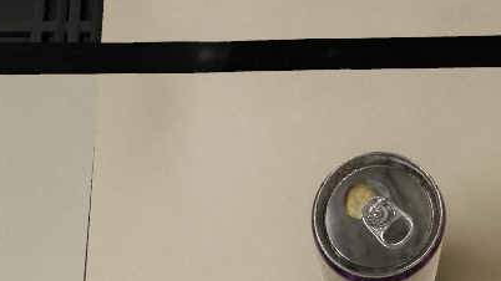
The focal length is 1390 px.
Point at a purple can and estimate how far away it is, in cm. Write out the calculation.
Pixel: (393, 259)
Opposite edges: (314, 244), (442, 244)
Span in pixels = 442 - 314 = 128 px
True span ≈ 5.3 cm
Distance from the camera = focal length * true span / span in pixels = 1390 * 5.3 / 128 = 57.6 cm
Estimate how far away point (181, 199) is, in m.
0.73
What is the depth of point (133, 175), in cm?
74.0
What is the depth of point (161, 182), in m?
0.74
